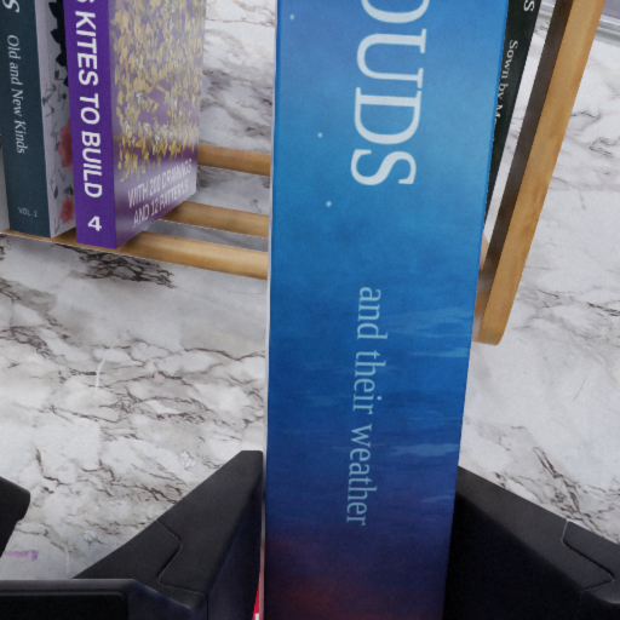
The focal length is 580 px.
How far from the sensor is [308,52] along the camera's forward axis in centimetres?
6.4

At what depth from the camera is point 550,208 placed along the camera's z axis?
16.59 inches

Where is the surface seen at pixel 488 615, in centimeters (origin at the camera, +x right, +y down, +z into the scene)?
(2.3, 4.0, 7.6)

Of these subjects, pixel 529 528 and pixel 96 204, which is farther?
pixel 96 204

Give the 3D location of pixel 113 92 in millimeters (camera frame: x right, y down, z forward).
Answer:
(-85, -94, 254)

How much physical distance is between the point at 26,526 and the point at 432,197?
0.36m

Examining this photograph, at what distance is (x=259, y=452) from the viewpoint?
0.10 metres

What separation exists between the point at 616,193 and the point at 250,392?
0.30 metres

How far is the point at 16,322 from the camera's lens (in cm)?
39.1

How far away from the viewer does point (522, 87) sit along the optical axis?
46.1cm

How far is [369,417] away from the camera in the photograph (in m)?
0.08

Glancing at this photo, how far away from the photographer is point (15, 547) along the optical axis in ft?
1.12

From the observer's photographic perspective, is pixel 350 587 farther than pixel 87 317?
No

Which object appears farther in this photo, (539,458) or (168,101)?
(539,458)

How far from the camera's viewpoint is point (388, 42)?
0.06m

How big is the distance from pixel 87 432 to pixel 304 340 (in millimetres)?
331
